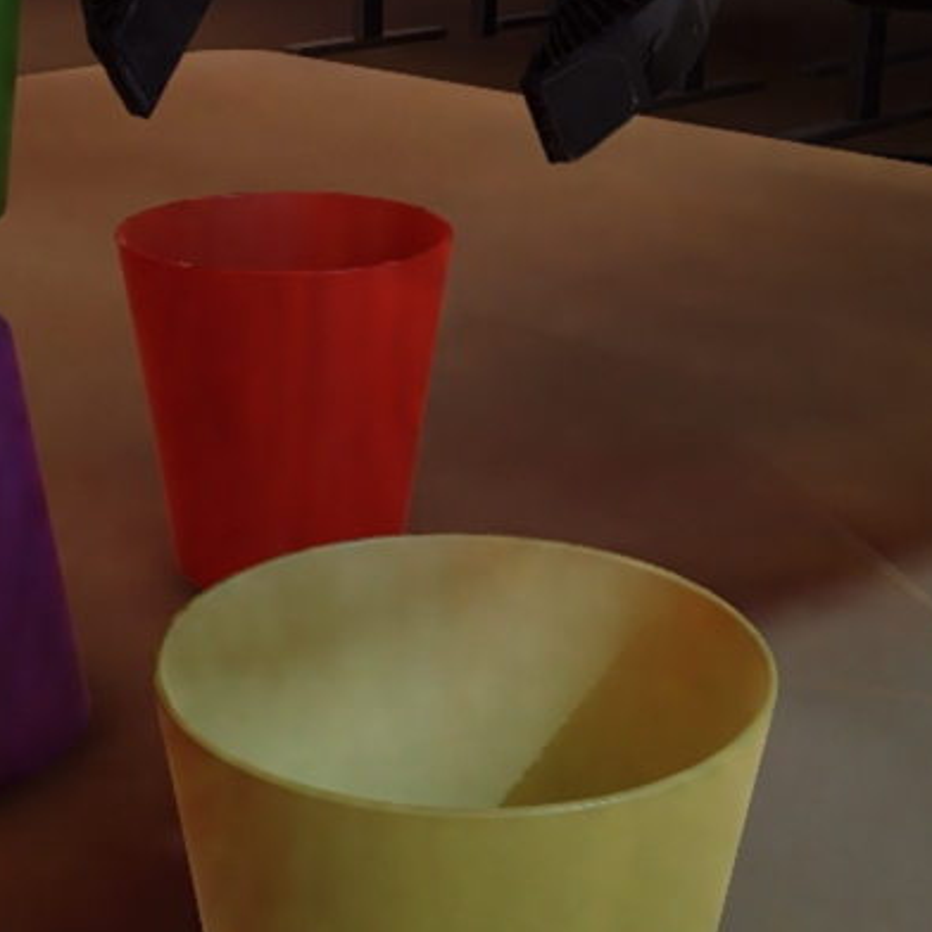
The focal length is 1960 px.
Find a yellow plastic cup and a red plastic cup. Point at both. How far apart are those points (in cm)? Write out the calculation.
Yellow plastic cup: pixel (383, 721), depth ≈ 27.6 cm
Red plastic cup: pixel (305, 326), depth ≈ 40.8 cm
Difference in the image plane ≈ 6.6 cm
Depth difference = 40.8 - 27.6 = 13.2 cm
Distance = √(difference in the image plane² + depth difference²) = √(6.6² + 13.2²) = 14.8 cm
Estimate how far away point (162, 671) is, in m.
0.233
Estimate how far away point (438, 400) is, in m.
0.577
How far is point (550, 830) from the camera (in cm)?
20.4
